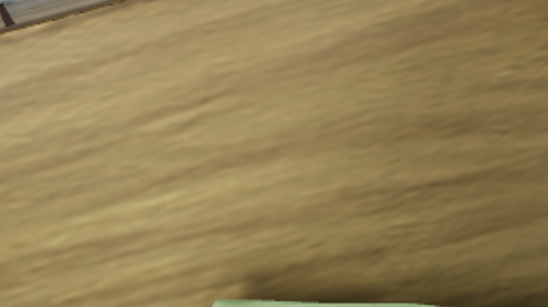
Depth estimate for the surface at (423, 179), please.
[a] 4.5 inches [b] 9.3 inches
[b]
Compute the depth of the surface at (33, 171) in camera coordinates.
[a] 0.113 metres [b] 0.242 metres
[b]
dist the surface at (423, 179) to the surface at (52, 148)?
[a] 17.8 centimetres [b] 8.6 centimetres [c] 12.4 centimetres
[b]
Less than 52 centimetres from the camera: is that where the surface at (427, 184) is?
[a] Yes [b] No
[a]
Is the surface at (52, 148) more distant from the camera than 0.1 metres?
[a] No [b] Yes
[b]
